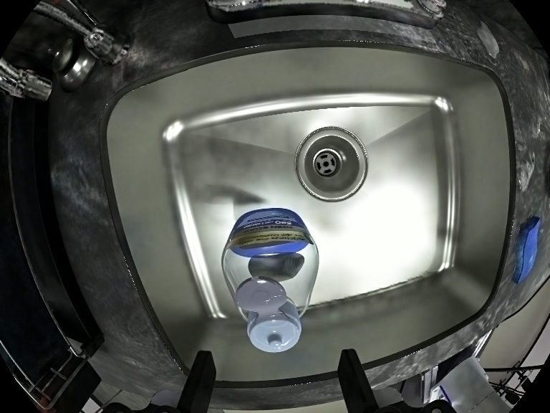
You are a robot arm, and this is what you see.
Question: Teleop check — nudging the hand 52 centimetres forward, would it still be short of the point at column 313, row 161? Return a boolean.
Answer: False

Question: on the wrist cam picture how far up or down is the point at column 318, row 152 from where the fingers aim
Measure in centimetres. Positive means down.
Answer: -12.6

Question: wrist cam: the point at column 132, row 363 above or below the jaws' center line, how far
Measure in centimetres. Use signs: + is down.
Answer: 18.9

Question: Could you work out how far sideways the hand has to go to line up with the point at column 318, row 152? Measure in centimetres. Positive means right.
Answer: 7.1

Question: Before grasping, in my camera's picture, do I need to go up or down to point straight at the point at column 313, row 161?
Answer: up

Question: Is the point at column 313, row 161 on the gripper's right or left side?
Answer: right

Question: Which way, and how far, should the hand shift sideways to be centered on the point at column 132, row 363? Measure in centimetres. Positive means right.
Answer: -22.7

